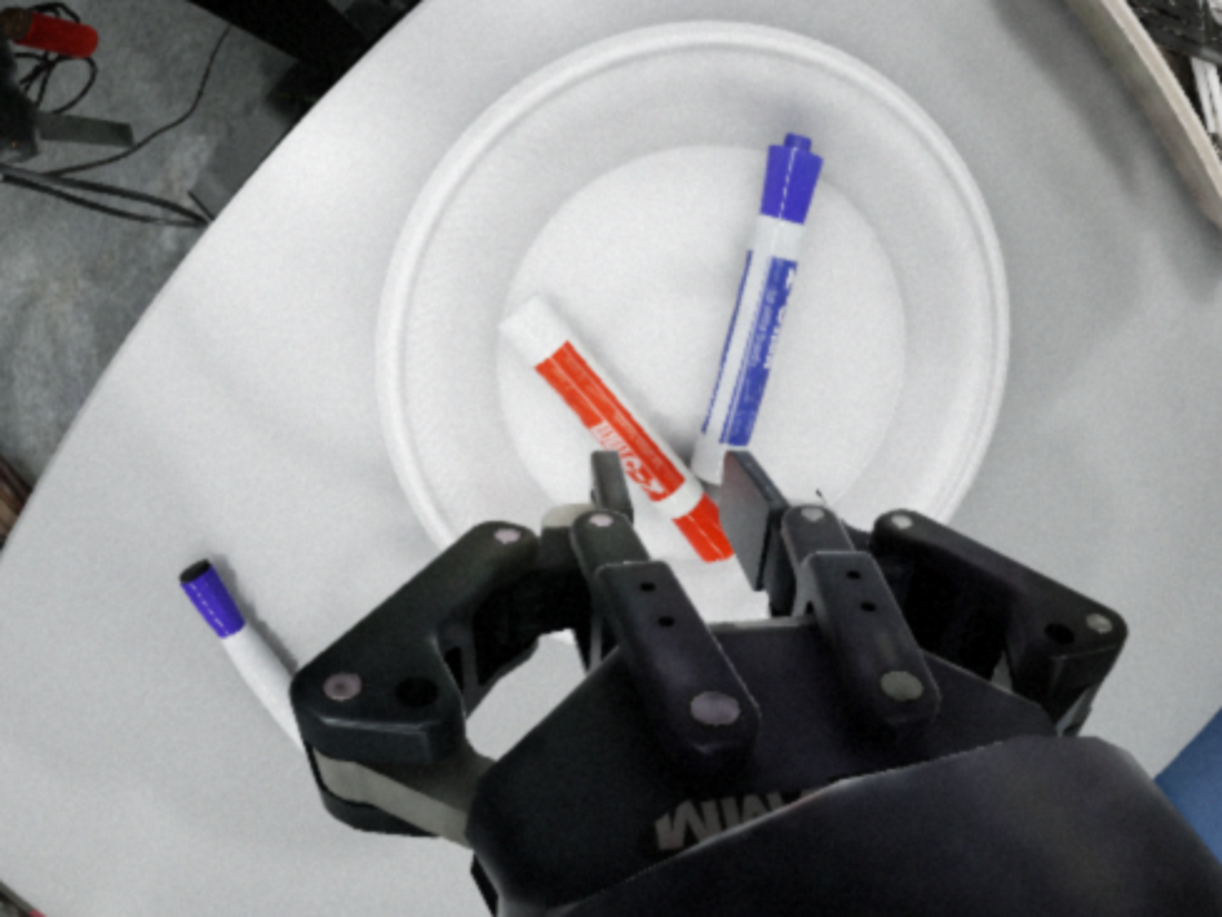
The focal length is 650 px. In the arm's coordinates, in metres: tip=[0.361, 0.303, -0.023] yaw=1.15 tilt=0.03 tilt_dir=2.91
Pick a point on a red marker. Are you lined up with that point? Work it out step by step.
Red marker: at (597, 389)
Where the gripper would land: (644, 426)
Gap right in the image ≈ -0.017 m
Gap up in the image ≈ 0.013 m
Image right, in the arm's axes = (cos(yaw), sin(yaw)) = (cos(1.15), sin(1.15)) = (0.408, 0.913)
Image up, in the arm's axes = (-sin(yaw), cos(yaw)) = (-0.913, 0.408)
Move = gap right * image right + gap up * image up = -0.017 * (0.408, 0.913) + 0.013 * (-0.913, 0.408) = (-0.019, -0.010) m
Goal = tip + move = (0.361, 0.303) + (-0.019, -0.010) = (0.342, 0.293) m
Distance to move = sqrt((-0.019)^2 + (-0.010)^2) = 0.021 m
Lined up (within 0.02 m)? 0.021 >= 0.02, so no
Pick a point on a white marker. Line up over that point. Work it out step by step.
White marker: at (244, 655)
Where the gripper would land: (644, 426)
Gap right in the image ≈ -0.164 m
Gap up in the image ≈ -0.108 m
Image right, in the arm's axes = (cos(yaw), sin(yaw)) = (cos(1.15), sin(1.15)) = (0.408, 0.913)
Image up, in the arm's axes = (-sin(yaw), cos(yaw)) = (-0.913, 0.408)
Move = gap right * image right + gap up * image up = -0.164 * (0.408, 0.913) + (-0.108) * (-0.913, 0.408) = (0.032, -0.194) m
Goal = tip + move = (0.361, 0.303) + (0.032, -0.194) = (0.393, 0.109) m
Distance to move = sqrt(0.032^2 + (-0.194)^2) = 0.197 m
Lined up before moving (within 0.02 m)? 0.197 >= 0.02, so no
